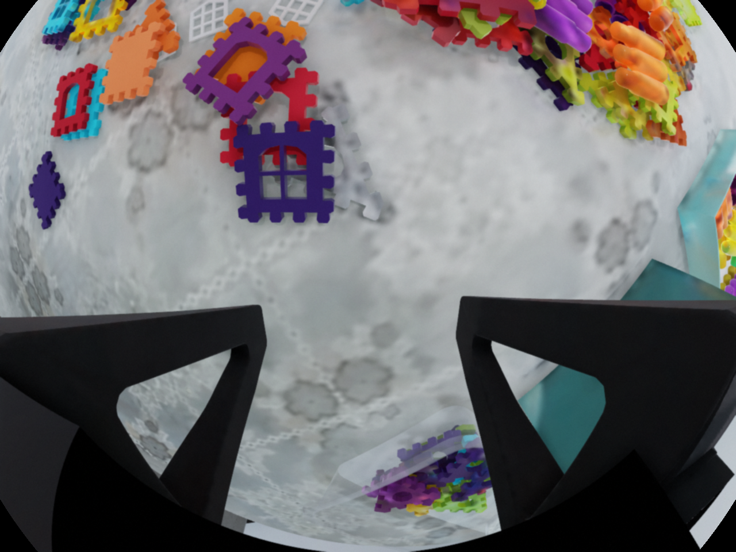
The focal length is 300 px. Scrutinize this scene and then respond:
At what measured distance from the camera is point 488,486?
176mm

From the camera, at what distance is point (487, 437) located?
6.0cm

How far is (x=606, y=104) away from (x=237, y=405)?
22.5 centimetres

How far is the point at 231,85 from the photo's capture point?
10.9 centimetres

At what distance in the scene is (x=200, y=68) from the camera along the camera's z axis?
3.94 inches

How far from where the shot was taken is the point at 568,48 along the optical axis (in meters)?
0.103

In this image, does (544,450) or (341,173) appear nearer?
(544,450)

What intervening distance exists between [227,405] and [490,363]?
0.068m

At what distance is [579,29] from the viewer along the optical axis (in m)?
0.085

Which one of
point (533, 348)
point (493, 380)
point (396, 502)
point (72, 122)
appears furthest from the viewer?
point (396, 502)

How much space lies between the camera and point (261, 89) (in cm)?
10.4

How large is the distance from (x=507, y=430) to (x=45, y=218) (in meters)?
0.300

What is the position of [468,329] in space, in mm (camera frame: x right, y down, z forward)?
(28, 15, 78)

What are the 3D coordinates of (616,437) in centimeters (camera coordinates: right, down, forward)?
(3.1, 2.0, 2.3)

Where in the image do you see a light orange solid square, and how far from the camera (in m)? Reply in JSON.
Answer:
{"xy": [126, 60], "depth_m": 0.097}

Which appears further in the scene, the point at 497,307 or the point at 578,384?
the point at 578,384

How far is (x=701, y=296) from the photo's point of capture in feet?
0.331

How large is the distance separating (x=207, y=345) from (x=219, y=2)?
17.9cm
